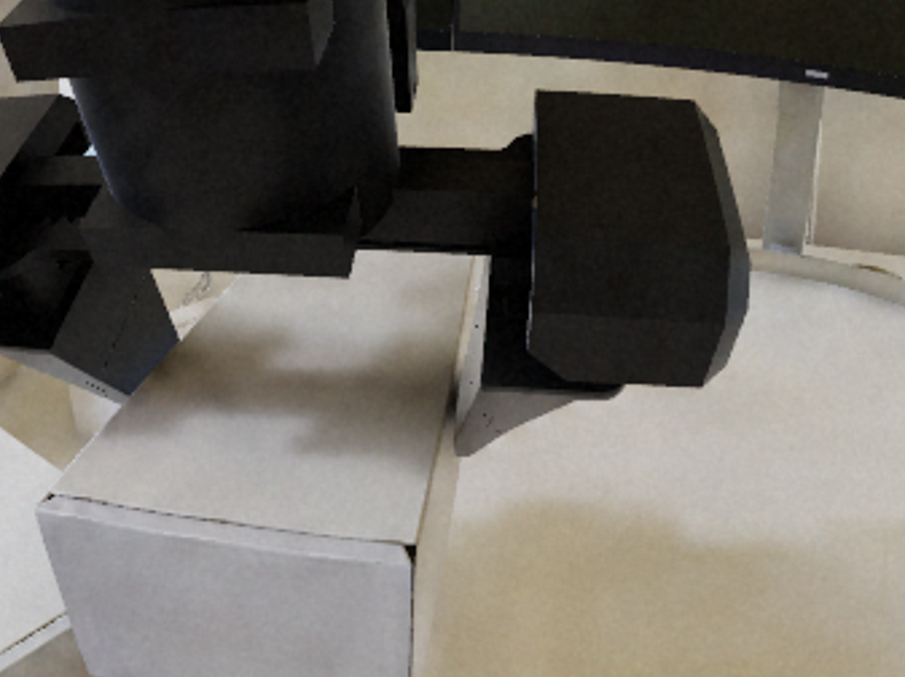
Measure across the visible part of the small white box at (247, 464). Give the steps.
Physical size ~ 8.4 cm
Opposite edges: (91, 439), (453, 499)
Size in pixels = sqrt((453 - 91)**2 + (499 - 439)**2) = 367 px
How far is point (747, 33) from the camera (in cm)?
56.0
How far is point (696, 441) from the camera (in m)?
0.446
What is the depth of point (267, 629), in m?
0.147
